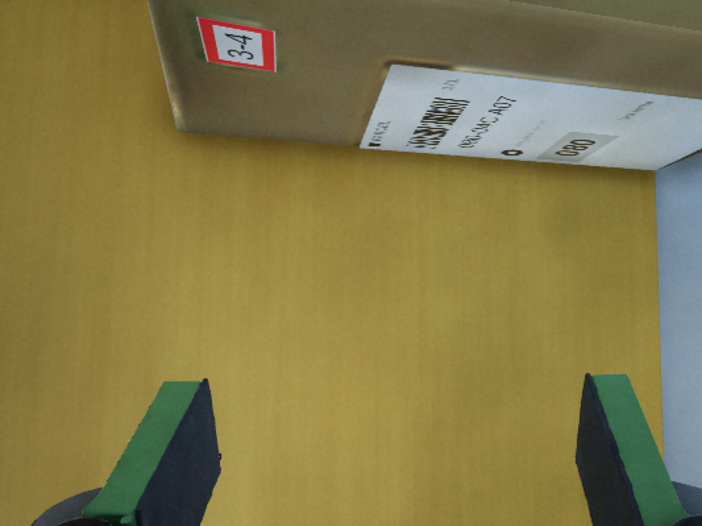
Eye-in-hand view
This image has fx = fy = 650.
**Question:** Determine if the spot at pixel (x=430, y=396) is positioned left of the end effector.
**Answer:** No.

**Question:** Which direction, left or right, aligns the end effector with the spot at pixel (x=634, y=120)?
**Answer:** I'm going with right.

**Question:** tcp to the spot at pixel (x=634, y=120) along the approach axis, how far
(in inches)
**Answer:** The spot at pixel (x=634, y=120): 3.9 inches.

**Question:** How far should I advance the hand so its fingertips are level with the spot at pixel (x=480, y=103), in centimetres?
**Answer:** Around 8.9 centimetres forward.

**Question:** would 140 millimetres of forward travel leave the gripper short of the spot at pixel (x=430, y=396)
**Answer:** No.

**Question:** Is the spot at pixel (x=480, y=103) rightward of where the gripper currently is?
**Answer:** Yes.

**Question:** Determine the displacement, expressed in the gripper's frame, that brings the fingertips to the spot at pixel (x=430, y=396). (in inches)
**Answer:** The hand-frame displacement from the fingertips to the spot at pixel (x=430, y=396) is 0.5 inches right, 2.3 inches down and 3.7 inches forward.

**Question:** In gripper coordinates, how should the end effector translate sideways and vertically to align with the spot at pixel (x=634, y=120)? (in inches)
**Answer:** Aligning the claw with the spot at pixel (x=634, y=120) in the end effector's frame takes 3.2 inches right and 1.9 inches up.

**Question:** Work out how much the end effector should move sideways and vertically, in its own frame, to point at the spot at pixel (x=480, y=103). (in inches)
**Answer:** The gripper should go 1.0 inches right and 2.1 inches up.

